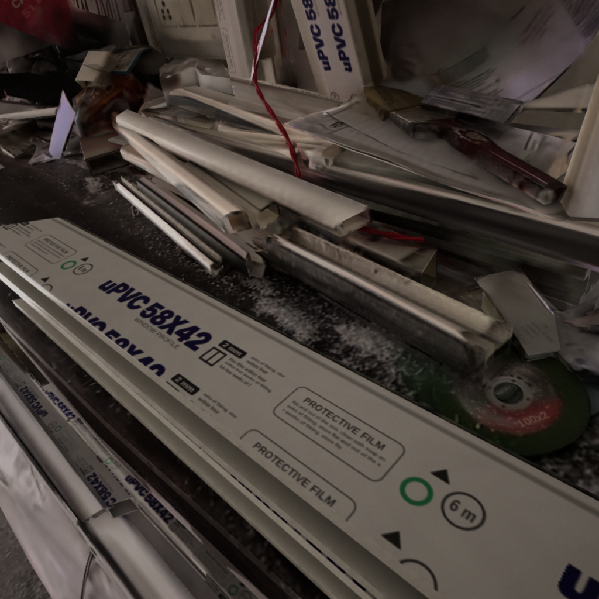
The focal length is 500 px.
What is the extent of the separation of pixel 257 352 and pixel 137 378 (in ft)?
0.294

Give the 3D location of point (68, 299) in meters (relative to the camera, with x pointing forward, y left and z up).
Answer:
(0.301, 0.140, 0.000)

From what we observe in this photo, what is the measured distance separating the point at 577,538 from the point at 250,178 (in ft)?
1.271

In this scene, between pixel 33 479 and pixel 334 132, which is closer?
pixel 334 132

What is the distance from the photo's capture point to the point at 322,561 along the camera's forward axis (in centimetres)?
20.0

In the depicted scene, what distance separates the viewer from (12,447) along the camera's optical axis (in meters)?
0.800

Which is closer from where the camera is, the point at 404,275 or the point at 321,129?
the point at 404,275

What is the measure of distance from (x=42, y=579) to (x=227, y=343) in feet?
2.500

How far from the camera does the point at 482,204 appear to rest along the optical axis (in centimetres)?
34.6

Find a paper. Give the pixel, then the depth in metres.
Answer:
[447, 167], 0.368 metres

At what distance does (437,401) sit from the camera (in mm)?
297

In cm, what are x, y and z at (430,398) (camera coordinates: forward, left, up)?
(30.3, -8.0, -6.1)

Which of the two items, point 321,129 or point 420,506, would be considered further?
point 321,129

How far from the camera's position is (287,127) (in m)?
0.531

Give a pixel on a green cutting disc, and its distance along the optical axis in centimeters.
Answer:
(550,400), 28.6 centimeters

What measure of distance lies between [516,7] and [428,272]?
0.251m

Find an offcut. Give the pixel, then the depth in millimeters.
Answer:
(327, 211), 379 millimeters

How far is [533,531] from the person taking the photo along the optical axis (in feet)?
0.495

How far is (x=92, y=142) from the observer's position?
0.789m

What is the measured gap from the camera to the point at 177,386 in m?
0.225
